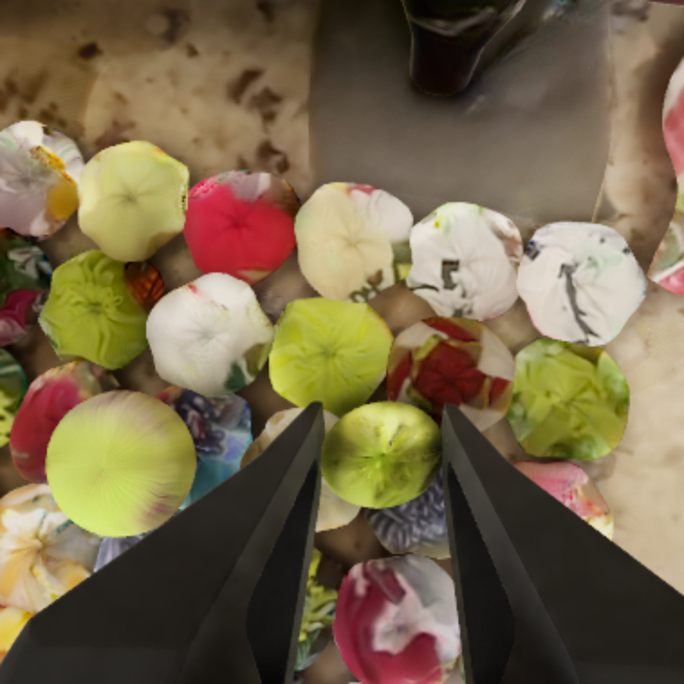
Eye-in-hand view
Is the lime green fabric yo-yo at (397, 443) in front of the surface at (269, 471), as seen from the camera? True or false?
false
From the camera, how far is the surface at (239, 8)?
roughly 149 millimetres
Measure how far the lime green fabric yo-yo at (397, 443) and the surface at (363, 210) are from each other.
roughly 69 millimetres
The surface at (363, 210) — depth?
roughly 132 millimetres
Please tell me the depth of the surface at (663, 20) as seen from the camera.
roughly 135 millimetres
depth from camera for the surface at (29, 277)
roughly 140 millimetres
I want to know how far the surface at (318, 578) is from the camera.
roughly 125 millimetres
